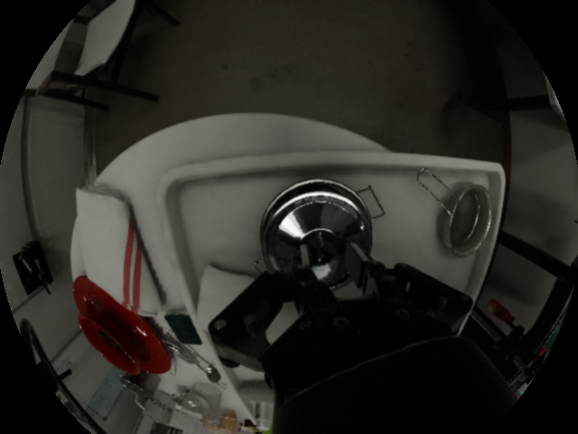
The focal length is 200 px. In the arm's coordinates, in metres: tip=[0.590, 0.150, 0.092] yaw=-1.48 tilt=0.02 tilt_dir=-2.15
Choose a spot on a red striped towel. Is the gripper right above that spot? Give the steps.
Red striped towel: pixel (97, 212)
Spot straight below the gripper: (325, 252)
Error right in the image ≈ -0.262 m
Error up in the image ≈ 0.041 m
Image right, in the arm's axes = (cos(yaw), sin(yaw)) = (cos(-1.48), sin(-1.48)) = (0.091, -0.996)
Image up, in the arm's axes = (-sin(yaw), cos(yaw)) = (0.996, 0.091)
Move = error right · image right + error up · image up = -0.262 · (0.091, -0.996) + 0.041 · (0.996, 0.091) = (0.017, 0.265) m
New position = tip + move = (0.590, 0.150) + (0.017, 0.265) = (0.607, 0.415) m
Distance to move = √(0.017² + 0.265²) = 0.266 m
Lined up (within 0.02 m)? 0.266 ≥ 0.02, so no
